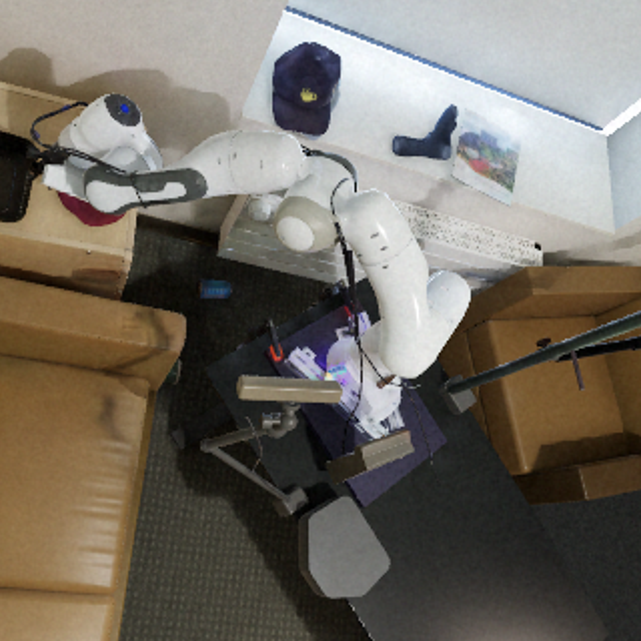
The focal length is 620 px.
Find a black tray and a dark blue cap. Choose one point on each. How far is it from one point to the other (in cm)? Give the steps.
Black tray: pixel (1, 153), depth ≈ 145.8 cm
Dark blue cap: pixel (303, 93), depth ≈ 166.7 cm
Offset in the image plane ≈ 74.4 cm
Depth offset = 166.7 - 145.8 = 20.9 cm
Straight-line distance = √(offset in the image plane² + depth offset²) = √(74.4² + 20.9²) = 77.3 cm
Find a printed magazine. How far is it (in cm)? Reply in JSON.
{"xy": [477, 169], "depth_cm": 193.8}
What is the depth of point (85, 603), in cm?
155.4
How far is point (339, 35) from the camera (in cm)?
188.4
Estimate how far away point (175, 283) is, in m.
2.31
